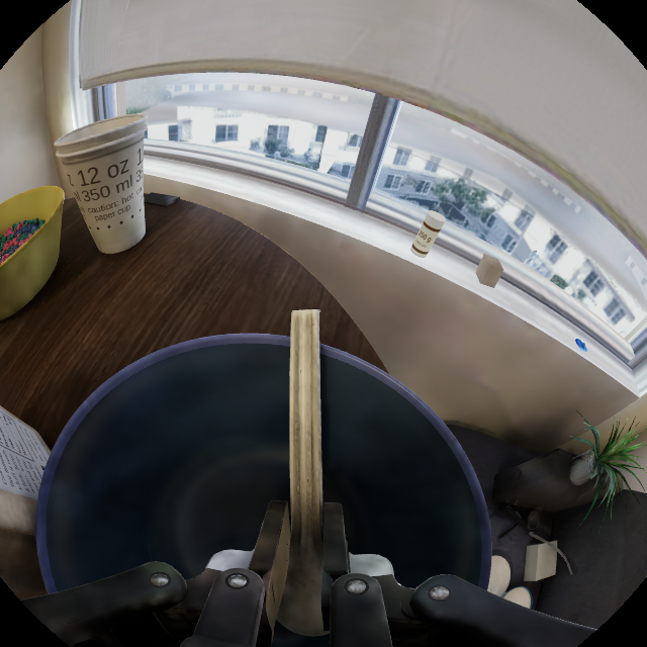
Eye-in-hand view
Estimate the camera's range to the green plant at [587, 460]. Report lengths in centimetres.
About 45.1 centimetres
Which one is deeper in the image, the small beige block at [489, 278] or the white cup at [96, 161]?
The small beige block
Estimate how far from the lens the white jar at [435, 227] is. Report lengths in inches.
About 23.5 inches
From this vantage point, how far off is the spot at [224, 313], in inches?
About 8.1 inches
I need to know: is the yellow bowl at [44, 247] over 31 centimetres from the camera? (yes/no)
No
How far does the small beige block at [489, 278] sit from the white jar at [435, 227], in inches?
About 8.2 inches
